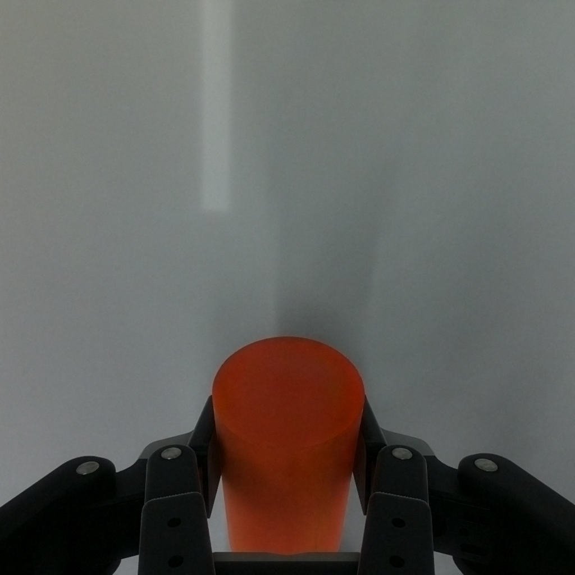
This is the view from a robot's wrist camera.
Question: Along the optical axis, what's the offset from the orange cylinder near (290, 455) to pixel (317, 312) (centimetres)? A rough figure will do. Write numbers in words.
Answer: Eleven centimetres.

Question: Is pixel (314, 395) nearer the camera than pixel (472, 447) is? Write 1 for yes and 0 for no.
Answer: 1

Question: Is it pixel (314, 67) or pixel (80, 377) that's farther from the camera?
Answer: Pixel (80, 377).

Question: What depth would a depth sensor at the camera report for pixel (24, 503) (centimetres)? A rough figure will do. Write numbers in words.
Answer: Nine centimetres.

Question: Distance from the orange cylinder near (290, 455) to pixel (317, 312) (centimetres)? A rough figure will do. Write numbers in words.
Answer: Eleven centimetres.

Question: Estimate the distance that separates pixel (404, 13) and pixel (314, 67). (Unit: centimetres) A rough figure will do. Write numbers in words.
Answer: Four centimetres.

